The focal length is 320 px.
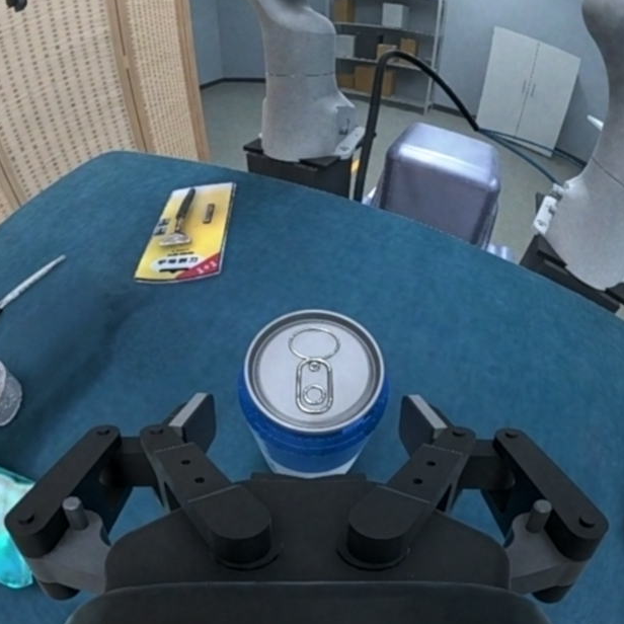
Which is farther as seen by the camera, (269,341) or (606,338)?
(606,338)

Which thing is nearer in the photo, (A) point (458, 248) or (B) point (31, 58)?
(A) point (458, 248)

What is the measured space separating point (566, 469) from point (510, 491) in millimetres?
193

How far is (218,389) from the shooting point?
0.242m

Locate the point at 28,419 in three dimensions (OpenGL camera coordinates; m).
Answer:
(-0.258, -0.101, -0.206)

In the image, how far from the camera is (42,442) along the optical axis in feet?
0.642

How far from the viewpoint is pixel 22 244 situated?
367mm

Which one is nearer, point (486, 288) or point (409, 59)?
point (486, 288)

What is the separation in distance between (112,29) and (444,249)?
1.144 m

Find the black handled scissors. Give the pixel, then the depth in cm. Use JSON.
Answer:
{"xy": [4, 303], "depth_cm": 28.6}

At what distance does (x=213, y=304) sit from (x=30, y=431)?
0.218 m

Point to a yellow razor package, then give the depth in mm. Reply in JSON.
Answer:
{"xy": [191, 243], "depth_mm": 348}

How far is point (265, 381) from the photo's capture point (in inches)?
4.82

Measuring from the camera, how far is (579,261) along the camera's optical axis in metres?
0.322

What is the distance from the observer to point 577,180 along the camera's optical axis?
1.026 feet

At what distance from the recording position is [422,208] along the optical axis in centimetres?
52.8

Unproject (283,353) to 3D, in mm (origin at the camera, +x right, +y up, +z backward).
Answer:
(-12, -17, -131)

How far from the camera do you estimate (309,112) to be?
428 mm
